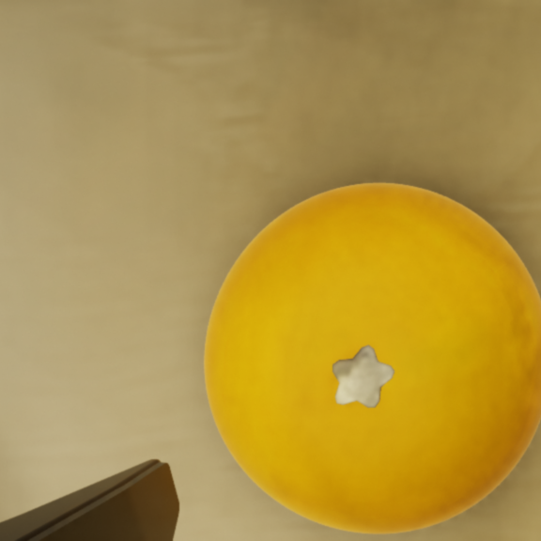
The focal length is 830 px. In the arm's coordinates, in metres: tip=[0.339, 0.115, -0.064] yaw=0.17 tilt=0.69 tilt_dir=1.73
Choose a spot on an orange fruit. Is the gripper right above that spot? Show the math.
Orange fruit: pixel (416, 343)
Going straight down, the gripper lands at: (412, 438)
Error right in the image ≈ 0.001 m
Error up in the image ≈ 0.018 m
Image right, in the arm's axes = (cos(yaw), sin(yaw)) = (cos(0.17), sin(0.17)) = (0.986, 0.169)
Image up, in the arm's axes = (-sin(yaw), cos(yaw)) = (-0.169, 0.986)
Move = error right * image right + error up * image up = 0.001 * (0.986, 0.169) + 0.018 * (-0.169, 0.986) = (-0.002, 0.018) m
New position = tip + move = (0.339, 0.115) + (-0.002, 0.018) = (0.337, 0.133) m
Length of the move = sqrt((-0.002)^2 + 0.018^2) = 0.018 m
Lined up (within 0.02 m)? 0.018 < 0.02, so yes
